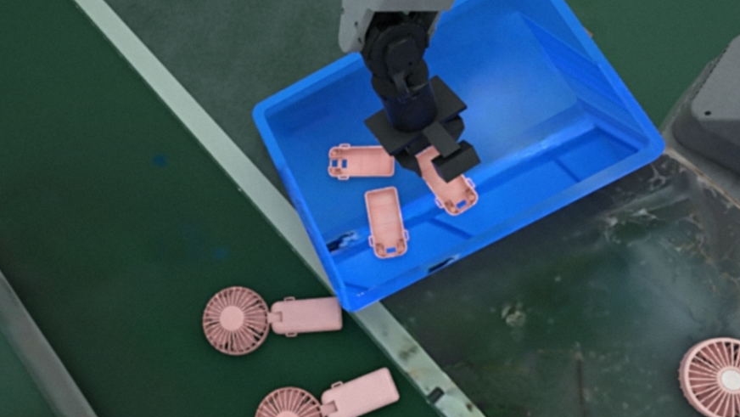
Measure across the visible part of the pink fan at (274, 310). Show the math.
Actual size ≈ 17.3 cm
Edge pixels: (203, 329), (324, 298)
Size in the image = √((324 - 203)² + (329 - 298)²) = 125 px
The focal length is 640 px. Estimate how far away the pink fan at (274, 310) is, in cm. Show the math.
Distance = focal length · actual size / size in the image = 640 · 17.3 / 125 = 88.6 cm
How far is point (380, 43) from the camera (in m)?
0.605
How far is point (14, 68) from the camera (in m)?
1.070
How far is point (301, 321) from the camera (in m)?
0.834
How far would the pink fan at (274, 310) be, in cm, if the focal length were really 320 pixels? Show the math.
Distance = focal length · actual size / size in the image = 320 · 17.3 / 125 = 44.3 cm
